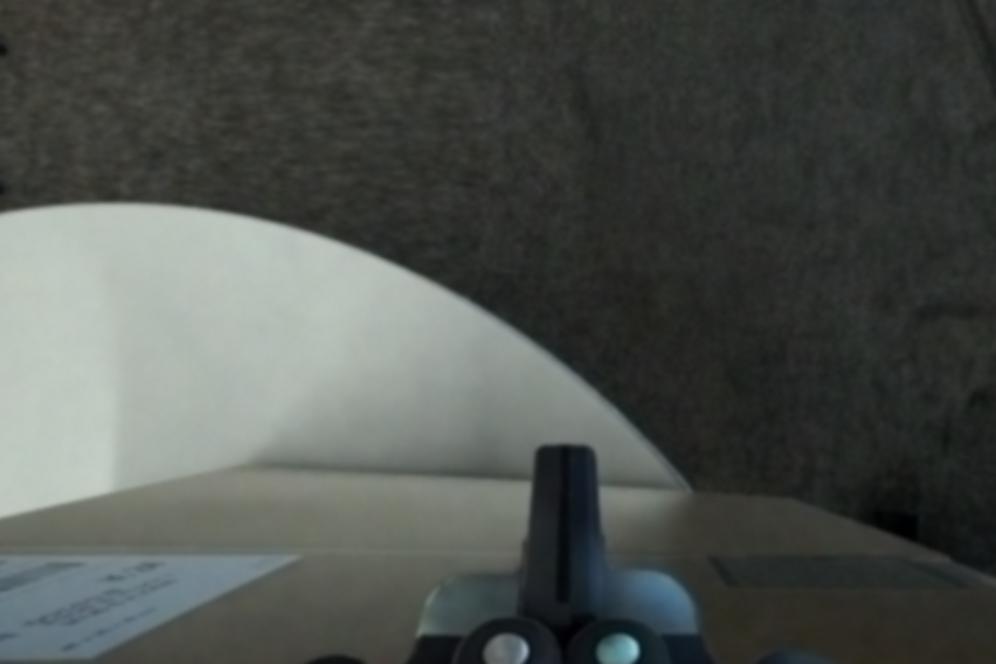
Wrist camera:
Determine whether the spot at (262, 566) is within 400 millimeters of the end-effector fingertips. yes
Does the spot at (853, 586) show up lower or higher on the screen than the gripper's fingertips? lower
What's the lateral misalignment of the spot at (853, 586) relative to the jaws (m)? 0.091 meters right
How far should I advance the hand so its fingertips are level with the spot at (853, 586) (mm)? 54 millimeters
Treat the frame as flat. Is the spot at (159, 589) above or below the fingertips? below
